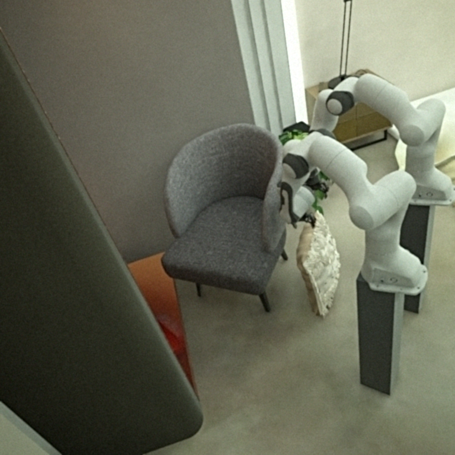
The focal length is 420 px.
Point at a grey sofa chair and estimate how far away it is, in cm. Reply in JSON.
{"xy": [224, 198], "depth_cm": 262.4}
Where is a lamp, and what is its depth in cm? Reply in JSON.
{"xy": [333, 83], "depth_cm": 336.3}
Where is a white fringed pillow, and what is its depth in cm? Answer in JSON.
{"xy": [324, 266], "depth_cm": 221.4}
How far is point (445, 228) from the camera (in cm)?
264.3
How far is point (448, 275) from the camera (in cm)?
237.5
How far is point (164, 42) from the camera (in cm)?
219.0
